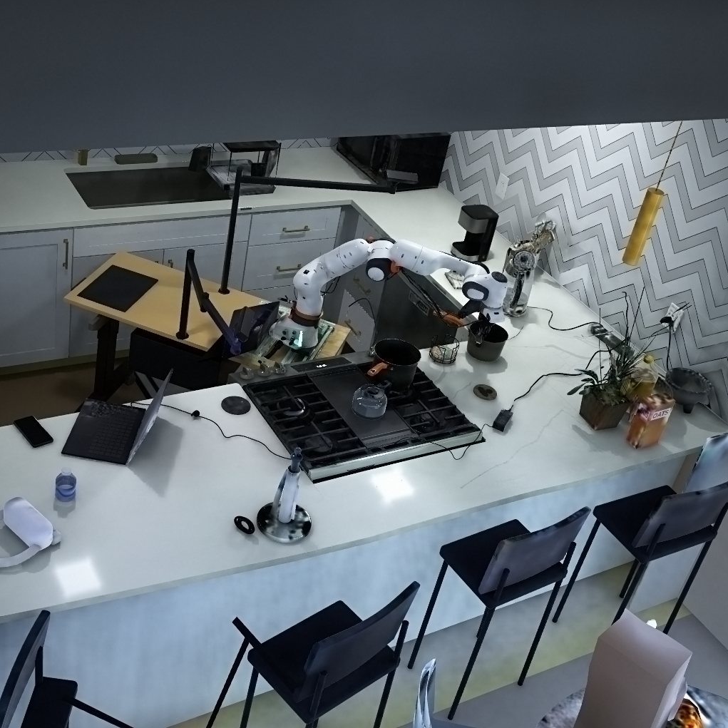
Give me the depth of the bar stool at pixel (320, 643). Use feet. Answer: 9.9 feet.
Tell which is farther away: the white headset at pixel (58, 533) or the dark pot at pixel (388, 357). Answer: The dark pot.
Q: distance between the dark pot at pixel (388, 357) and the white headset at pixel (58, 533)? Use feet. Answer: 5.2 feet.
What's the distance from my viewpoint to the dark grey bowl at pixel (688, 387)? Use feet. Answer: 15.0 feet.
What is the distance between the camera and the surface at (436, 485)? Use feet. Answer: 12.5 feet.
